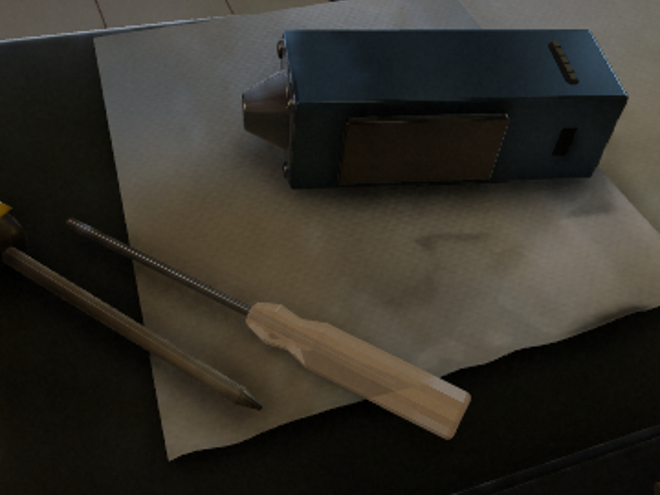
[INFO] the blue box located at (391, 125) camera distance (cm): 28.5
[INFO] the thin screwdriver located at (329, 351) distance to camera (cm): 24.9
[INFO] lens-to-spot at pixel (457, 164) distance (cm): 30.5
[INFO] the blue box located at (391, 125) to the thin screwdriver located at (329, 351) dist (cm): 8.5
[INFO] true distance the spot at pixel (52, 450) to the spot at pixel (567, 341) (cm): 17.0
